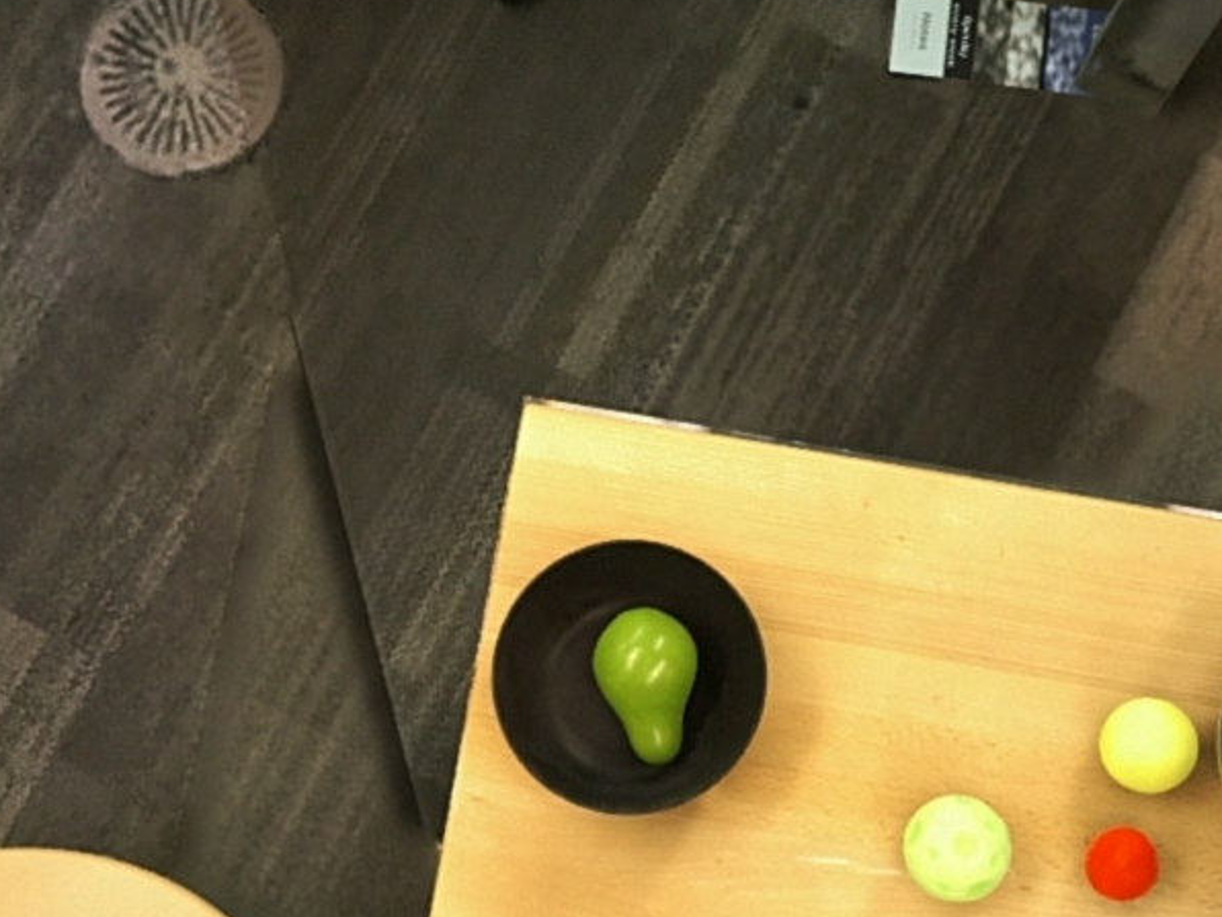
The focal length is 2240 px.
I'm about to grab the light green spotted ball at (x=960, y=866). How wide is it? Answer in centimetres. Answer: 6
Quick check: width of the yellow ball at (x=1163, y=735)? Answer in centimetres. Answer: 6
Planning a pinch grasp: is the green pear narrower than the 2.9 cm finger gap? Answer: no
